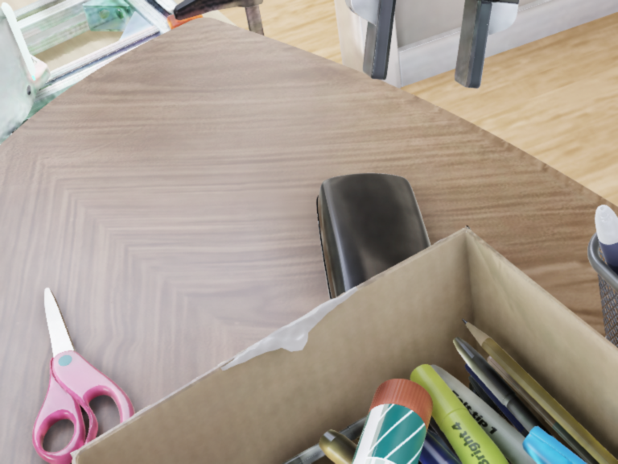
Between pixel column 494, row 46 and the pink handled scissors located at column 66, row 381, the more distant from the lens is pixel column 494, row 46.
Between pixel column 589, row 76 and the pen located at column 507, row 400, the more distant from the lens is pixel column 589, row 76.
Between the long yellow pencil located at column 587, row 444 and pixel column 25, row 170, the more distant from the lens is pixel column 25, row 170.
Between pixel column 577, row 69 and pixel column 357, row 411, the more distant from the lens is pixel column 577, row 69.
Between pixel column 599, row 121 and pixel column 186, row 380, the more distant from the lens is pixel column 599, row 121.
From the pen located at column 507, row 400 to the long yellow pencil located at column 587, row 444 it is 4.4 cm.
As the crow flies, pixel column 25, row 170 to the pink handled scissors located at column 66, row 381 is 21.0 cm.
